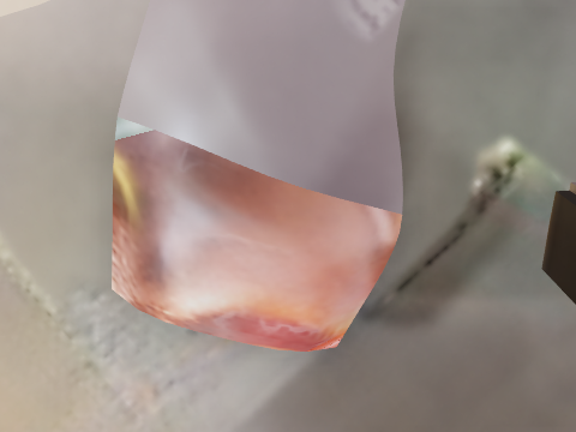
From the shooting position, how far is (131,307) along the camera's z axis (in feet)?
0.562

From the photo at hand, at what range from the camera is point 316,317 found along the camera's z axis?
0.145 m

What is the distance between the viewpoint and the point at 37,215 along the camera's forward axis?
172mm

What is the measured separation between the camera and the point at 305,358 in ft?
0.564

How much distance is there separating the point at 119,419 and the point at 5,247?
6.1 cm

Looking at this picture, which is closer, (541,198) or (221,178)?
(221,178)

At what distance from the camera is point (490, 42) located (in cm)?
17.6

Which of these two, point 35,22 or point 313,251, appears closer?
point 313,251

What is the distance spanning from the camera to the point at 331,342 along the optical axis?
0.152 m

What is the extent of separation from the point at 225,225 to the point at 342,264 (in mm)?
31

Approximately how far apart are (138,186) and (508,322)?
0.115 m

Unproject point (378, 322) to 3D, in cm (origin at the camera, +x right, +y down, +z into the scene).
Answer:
(2.7, 3.2, 17.3)

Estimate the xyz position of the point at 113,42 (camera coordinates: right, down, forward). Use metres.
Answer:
(-0.053, -0.052, 0.174)

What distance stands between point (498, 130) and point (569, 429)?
0.300 feet

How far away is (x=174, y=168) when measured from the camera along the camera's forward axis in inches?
5.17

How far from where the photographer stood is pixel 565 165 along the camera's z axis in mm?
176
